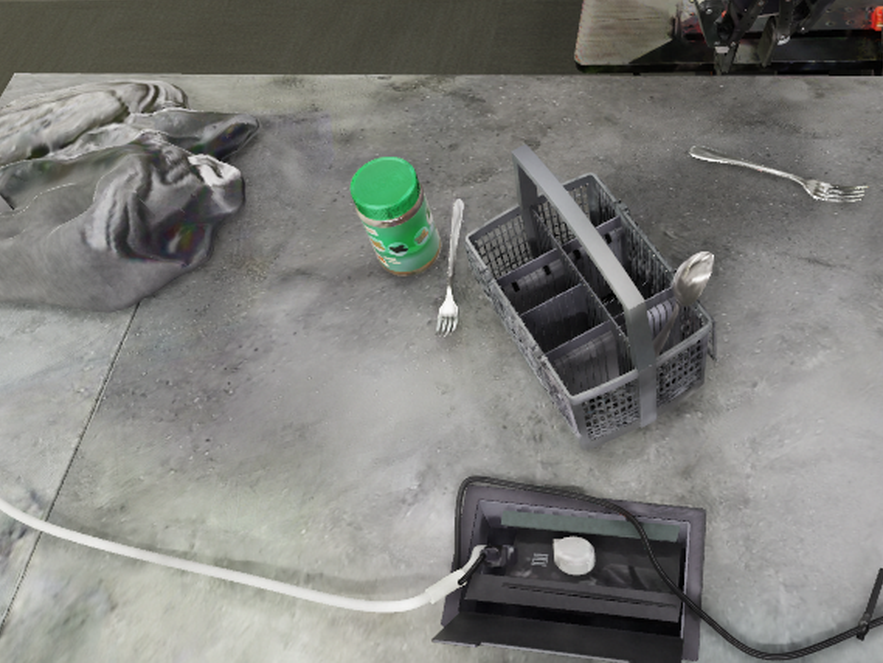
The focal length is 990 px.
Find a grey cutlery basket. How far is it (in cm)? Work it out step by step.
Location: (565, 301)
Edge pixels: (515, 185), (665, 411)
Span in the image = sqrt((665 - 515)^2 + (411 - 185)^2) = 271 px
Actual span: about 26.3 cm
Depth = focal length * actual span / span in the image = 990 * 26.3 / 271 = 96.1 cm
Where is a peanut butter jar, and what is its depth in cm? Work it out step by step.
Location: (419, 247)
Edge pixels: (372, 245), (434, 223)
Span in the image = sqrt((434 - 372)^2 + (245 - 223)^2) = 66 px
Actual span: about 7.2 cm
Depth = focal length * actual span / span in the image = 990 * 7.2 / 66 = 108.0 cm
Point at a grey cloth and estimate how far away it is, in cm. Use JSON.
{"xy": [104, 157], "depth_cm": 120.6}
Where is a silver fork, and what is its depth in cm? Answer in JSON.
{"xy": [817, 190], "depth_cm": 108.8}
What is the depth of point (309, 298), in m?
1.128
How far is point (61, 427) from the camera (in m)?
1.094
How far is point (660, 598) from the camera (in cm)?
88.1
